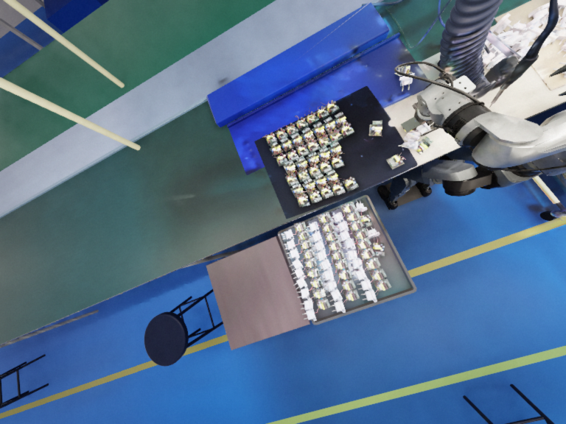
Measured in 3D, the distance from the black mat located at <362, 150> to the blue panel located at <321, 57> is 17.1 inches.
Between the blue panel located at <321, 57> and point <183, 101>, the lens is nearest to the blue panel located at <321, 57>.
The black mat located at <362, 150> lies at roughly 25.7 inches from the camera.
The distance between the lens and point <106, 55> is 39.7 inches.
